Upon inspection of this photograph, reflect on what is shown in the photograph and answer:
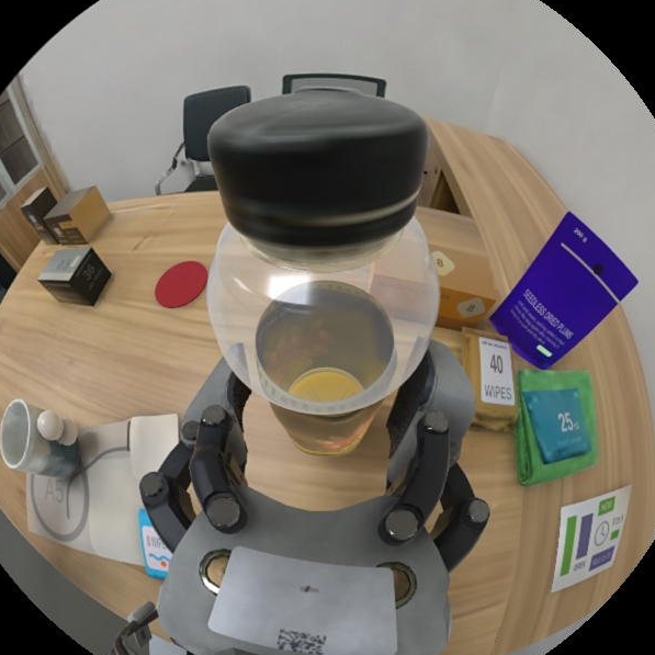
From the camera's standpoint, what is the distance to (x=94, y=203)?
42.0 centimetres

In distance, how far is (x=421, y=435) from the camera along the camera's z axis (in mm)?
72

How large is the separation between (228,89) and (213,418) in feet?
5.090

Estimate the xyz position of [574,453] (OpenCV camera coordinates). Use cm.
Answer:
(31.9, 16.0, 22.1)

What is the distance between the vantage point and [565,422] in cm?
24.2

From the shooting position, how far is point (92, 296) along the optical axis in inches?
13.64

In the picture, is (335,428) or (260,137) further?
(335,428)

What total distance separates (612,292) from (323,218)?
0.370 meters

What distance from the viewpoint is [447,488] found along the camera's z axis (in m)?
0.076

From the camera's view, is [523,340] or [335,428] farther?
[523,340]

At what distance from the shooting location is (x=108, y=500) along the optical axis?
0.682 ft

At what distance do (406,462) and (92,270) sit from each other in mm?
518

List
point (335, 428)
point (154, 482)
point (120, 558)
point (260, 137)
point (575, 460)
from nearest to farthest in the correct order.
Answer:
point (260, 137), point (154, 482), point (335, 428), point (120, 558), point (575, 460)

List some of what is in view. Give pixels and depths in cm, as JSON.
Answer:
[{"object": "teal sachet", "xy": [549, 426], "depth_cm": 24.2}, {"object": "black box", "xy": [83, 284], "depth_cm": 32.2}]

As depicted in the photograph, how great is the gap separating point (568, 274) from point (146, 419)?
53.3 centimetres

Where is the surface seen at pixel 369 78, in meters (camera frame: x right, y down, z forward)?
(0.180, -1.018, 0.780)

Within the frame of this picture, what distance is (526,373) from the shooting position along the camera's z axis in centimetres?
28.2

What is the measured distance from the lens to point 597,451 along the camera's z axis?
0.220m
